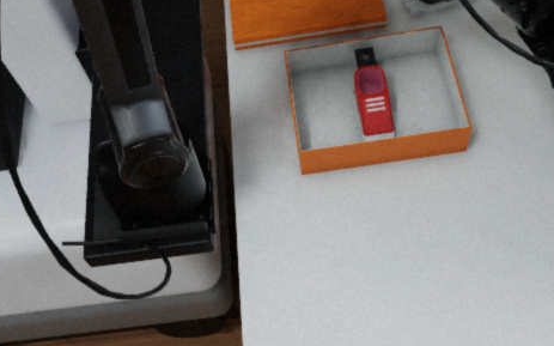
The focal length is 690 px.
> How far away does point (260, 93) sit from the point where this was shot? In cm, please.
84.8cm
> Compute the norm of the vector from point (513, 303) to point (69, 101). In cm, please.
64.4cm
> How far back from the lens is point (211, 50)? In cm, please.
188.6cm
